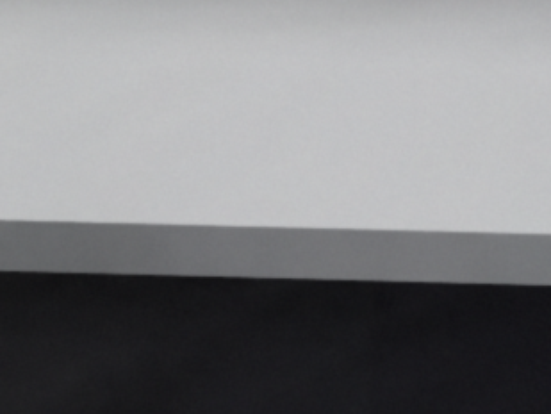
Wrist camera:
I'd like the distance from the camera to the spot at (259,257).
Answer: Estimated at 31.8 cm.
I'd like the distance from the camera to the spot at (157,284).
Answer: Estimated at 119.3 cm.
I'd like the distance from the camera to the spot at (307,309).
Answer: Estimated at 116.0 cm.
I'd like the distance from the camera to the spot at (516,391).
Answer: Estimated at 108.7 cm.
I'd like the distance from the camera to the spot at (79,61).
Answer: Estimated at 34.7 cm.
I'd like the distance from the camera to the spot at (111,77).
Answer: Estimated at 34.2 cm.
